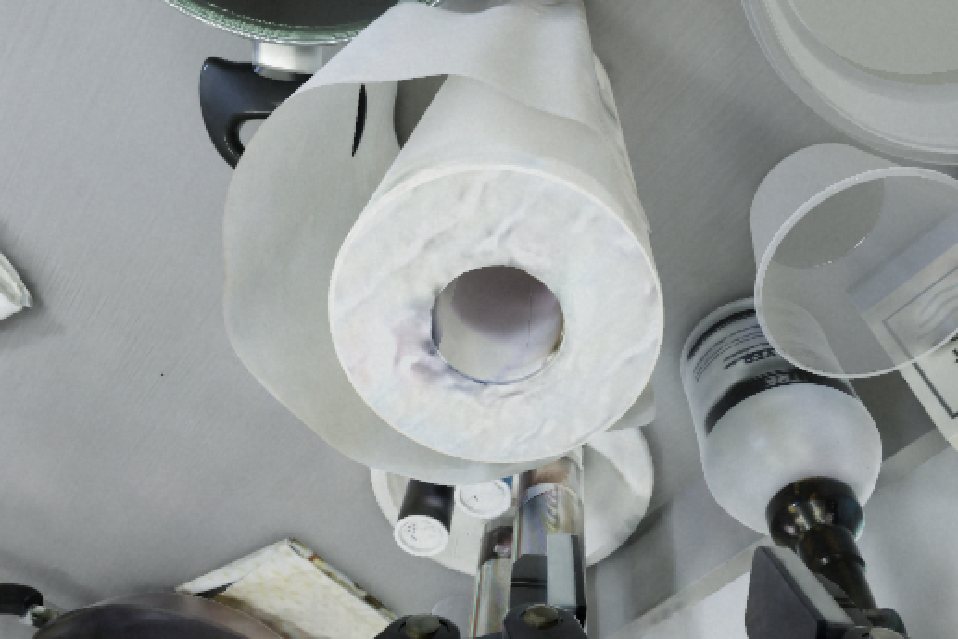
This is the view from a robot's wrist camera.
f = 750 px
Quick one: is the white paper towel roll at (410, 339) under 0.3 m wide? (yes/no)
Yes.

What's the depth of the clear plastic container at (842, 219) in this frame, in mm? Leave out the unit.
483

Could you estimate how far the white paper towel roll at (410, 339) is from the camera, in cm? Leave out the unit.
23.7

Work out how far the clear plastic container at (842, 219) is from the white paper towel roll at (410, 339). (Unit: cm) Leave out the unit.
36.5

